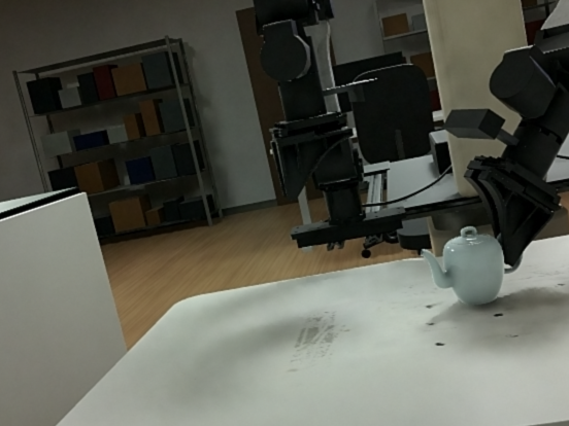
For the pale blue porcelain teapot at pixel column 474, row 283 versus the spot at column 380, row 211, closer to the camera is the pale blue porcelain teapot at pixel column 474, row 283.
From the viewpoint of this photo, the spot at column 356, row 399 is 0.66 meters away.
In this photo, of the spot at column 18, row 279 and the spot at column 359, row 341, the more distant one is the spot at column 18, row 279.
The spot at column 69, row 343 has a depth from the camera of 1.72 meters.
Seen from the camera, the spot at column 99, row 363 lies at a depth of 1.85 meters.
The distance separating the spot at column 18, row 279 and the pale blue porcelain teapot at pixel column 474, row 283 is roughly 1.08 meters.
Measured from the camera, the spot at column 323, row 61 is 1.16 meters away.
